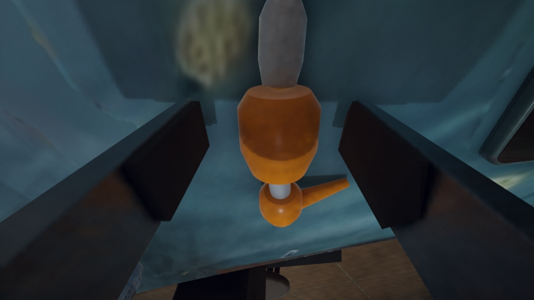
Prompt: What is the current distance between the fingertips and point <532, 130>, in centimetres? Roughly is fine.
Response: Something like 13 centimetres.

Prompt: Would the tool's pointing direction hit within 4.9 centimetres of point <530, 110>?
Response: No

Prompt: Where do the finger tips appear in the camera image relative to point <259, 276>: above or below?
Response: The finger tips appear above point <259, 276> in the camera image.

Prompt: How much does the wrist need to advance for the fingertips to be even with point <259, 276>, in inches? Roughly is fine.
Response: Roughly 3 inches ahead of the tips.

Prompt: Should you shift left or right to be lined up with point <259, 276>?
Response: Confirmed: left.

